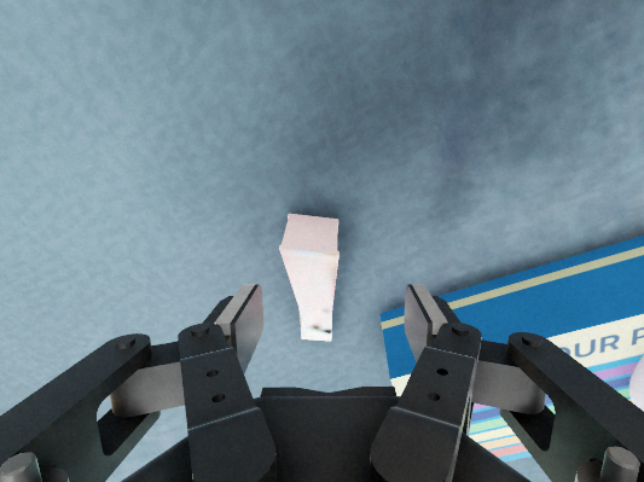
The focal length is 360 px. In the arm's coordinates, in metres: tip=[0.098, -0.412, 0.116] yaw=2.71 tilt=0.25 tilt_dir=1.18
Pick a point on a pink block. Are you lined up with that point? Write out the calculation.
Pink block: pixel (301, 238)
Where the gripper would land: (334, 275)
Offset right in the image ≈ -0.015 m
Offset up in the image ≈ 0.017 m
Image right, in the arm's axes = (cos(yaw), sin(yaw)) = (cos(2.71), sin(2.71)) = (-0.908, 0.418)
Image up, in the arm's axes = (-sin(yaw), cos(yaw)) = (-0.418, -0.908)
Move = offset right * image right + offset up * image up = -0.015 * (-0.908, 0.418) + 0.017 * (-0.418, -0.908) = (0.007, -0.022) m
Target = tip + move = (0.098, -0.412) + (0.007, -0.022) = (0.105, -0.434) m
Distance to move = sqrt(0.007^2 + (-0.022)^2) = 0.023 m
Lined up (within 0.02 m)? 0.023 >= 0.02, so no
